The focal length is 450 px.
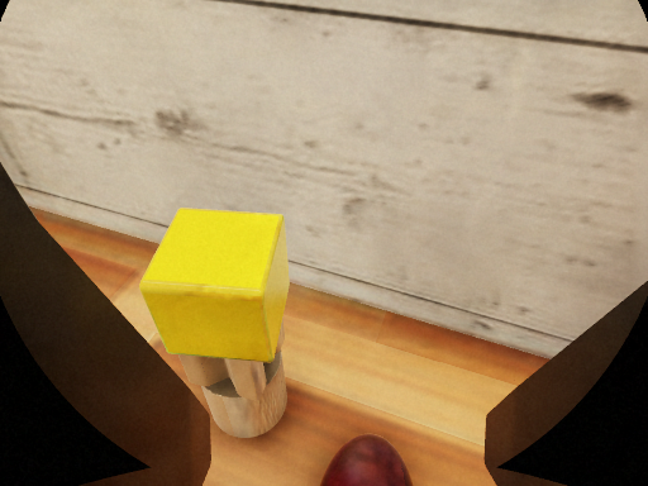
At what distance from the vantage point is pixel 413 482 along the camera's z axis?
0.150 meters

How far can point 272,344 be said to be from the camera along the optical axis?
0.117 meters

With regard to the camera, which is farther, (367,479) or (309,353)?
(309,353)

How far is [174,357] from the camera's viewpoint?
185mm

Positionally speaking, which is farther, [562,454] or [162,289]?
[162,289]

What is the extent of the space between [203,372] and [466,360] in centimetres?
10.6

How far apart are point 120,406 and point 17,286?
0.025 metres

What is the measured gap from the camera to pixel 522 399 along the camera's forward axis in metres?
0.081

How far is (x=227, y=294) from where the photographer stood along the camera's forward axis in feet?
0.333

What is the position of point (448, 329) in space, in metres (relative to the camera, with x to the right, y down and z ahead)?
(0.054, 0.037, 0.194)

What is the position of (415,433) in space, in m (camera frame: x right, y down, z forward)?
(0.033, 0.068, 0.162)

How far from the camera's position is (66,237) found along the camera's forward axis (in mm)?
237

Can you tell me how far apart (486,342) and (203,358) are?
119 mm

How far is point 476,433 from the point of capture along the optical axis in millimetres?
162

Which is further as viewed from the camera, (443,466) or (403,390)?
(403,390)

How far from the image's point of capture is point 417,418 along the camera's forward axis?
166 millimetres
